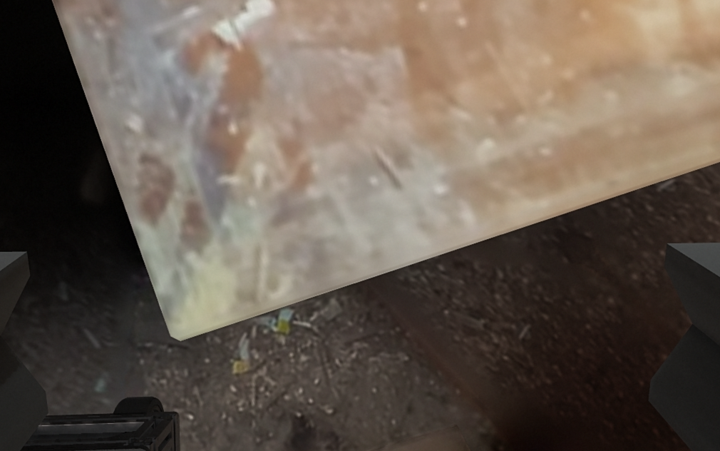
Question: Work out how far the surface at column 136, row 439 is from the camera's viewpoint.
a: 722 mm
b: 376 mm
Answer: a

Question: Work out how far the surface at column 698, row 397 is from the camera's viewpoint.
a: 164 mm
b: 81 mm
Answer: b

Question: Work out how far the surface at column 73, row 435 is from the camera's viewpoint.
a: 1605 mm
b: 6574 mm
c: 793 mm
d: 3248 mm
Answer: c

Question: Work out how far the surface at column 679, row 265 is from the camera's viewpoint.
a: 82 mm
b: 118 mm
Answer: a

Question: Work out how far the surface at column 661, row 412 is from the camera's viewpoint.
a: 87 mm
b: 180 mm
c: 125 mm
d: 61 mm
Answer: a

Question: Work out how far the surface at column 107, row 444 is from the camera's viewpoint.
a: 269 mm
b: 708 mm
c: 437 mm
Answer: b

Question: Depth reading at the surface at column 20, row 267?
a: 8 mm
b: 37 mm
c: 81 mm
d: 17 mm
Answer: c

